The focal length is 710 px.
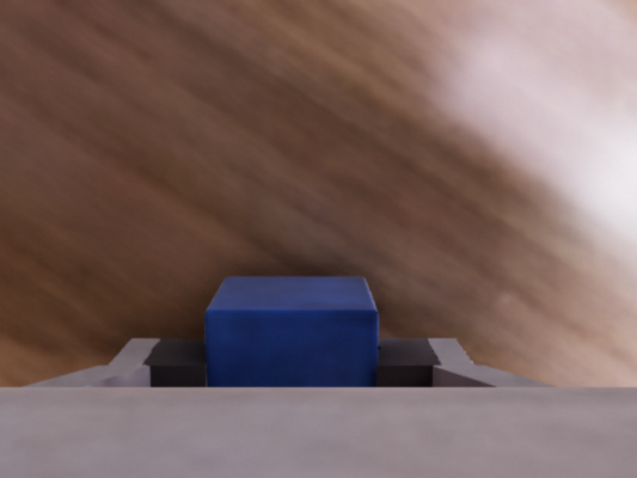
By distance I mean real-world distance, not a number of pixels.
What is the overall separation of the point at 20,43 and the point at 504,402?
4.37 inches

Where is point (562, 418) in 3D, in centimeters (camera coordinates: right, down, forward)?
(2.1, 1.5, 6.1)

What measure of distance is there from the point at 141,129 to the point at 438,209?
0.059 metres

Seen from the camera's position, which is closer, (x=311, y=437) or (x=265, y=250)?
(x=311, y=437)

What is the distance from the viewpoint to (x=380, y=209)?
137mm

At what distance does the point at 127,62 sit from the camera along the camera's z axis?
0.434 ft

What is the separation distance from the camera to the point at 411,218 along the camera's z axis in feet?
0.450

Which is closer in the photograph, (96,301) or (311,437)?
(311,437)

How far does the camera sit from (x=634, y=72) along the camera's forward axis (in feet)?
0.436

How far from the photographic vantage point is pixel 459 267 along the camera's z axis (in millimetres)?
139

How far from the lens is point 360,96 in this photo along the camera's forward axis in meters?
0.133

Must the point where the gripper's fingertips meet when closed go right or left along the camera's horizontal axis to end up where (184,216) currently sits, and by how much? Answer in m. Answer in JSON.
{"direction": "left", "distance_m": 0.022}

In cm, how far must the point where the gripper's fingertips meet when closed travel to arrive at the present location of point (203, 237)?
3.4

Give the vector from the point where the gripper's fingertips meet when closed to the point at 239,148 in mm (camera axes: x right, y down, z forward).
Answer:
(-11, -42, 11)

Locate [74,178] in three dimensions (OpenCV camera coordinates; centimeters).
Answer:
(-4.7, -1.2, 13.6)

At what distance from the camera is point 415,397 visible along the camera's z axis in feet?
0.215

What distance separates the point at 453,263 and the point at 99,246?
0.069 metres

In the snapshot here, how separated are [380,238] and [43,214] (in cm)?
6.5

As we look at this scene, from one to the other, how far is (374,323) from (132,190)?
5.8 centimetres

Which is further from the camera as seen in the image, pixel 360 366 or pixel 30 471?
pixel 360 366

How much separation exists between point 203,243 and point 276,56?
0.125 ft

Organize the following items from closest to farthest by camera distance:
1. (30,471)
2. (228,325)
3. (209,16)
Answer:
1. (30,471)
2. (228,325)
3. (209,16)

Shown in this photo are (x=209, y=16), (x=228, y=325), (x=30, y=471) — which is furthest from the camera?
(x=209, y=16)

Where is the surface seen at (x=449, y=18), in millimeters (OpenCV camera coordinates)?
(24, -41, 131)

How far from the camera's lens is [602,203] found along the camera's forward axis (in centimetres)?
13.7

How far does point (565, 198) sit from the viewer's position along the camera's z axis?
137mm
